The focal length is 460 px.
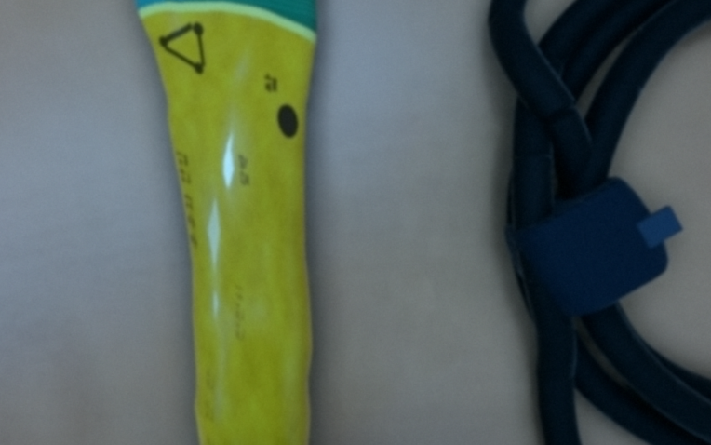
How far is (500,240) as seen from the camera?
7.0cm

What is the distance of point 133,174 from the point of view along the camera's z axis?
65 mm

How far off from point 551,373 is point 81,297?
0.226 ft

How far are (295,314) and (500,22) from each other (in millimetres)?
48

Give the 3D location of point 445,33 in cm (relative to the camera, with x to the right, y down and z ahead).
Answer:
(1.3, -2.8, 6.9)

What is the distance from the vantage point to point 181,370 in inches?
2.61

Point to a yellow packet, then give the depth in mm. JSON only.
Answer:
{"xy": [254, 31], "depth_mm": 60}

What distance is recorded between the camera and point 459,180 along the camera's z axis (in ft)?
0.229

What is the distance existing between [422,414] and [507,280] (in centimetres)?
2.4

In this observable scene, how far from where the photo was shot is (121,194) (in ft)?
0.214

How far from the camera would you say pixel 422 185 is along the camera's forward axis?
6.9 cm

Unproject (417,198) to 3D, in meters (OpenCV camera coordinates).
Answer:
(0.009, -0.004, 0.069)

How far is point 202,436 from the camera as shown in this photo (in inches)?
2.32

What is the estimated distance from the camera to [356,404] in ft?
0.226

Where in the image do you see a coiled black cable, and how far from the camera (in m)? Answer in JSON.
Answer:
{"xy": [624, 247], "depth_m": 0.059}

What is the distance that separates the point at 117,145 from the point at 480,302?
5.9cm
